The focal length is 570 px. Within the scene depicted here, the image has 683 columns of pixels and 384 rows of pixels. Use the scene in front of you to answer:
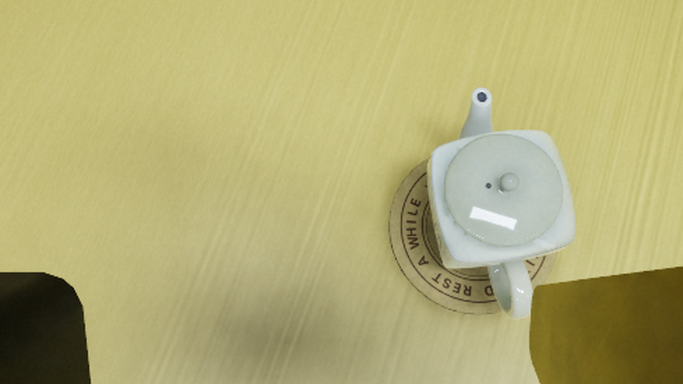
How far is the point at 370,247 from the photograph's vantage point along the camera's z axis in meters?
0.32

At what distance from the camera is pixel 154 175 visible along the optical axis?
1.106 feet

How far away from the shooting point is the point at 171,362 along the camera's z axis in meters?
0.31

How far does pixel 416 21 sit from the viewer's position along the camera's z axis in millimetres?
364

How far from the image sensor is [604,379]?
3.09 inches

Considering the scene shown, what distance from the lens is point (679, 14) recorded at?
1.195 ft

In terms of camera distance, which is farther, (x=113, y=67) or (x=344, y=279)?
(x=113, y=67)

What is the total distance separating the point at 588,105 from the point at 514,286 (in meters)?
0.16

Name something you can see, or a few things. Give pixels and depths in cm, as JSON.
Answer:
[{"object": "teapot lid", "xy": [495, 182], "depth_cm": 24.8}]

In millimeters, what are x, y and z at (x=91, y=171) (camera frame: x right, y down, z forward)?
(-145, -12, 338)

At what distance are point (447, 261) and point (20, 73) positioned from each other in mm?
281

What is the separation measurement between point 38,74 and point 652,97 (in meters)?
0.38

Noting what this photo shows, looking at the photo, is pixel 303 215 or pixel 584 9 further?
pixel 584 9

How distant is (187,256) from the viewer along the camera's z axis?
0.32 meters

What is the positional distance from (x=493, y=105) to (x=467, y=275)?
108mm

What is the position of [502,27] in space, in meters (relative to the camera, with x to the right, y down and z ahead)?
(0.102, -0.104, 0.363)

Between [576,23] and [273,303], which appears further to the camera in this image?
[576,23]

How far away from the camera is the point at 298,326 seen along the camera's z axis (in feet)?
1.02
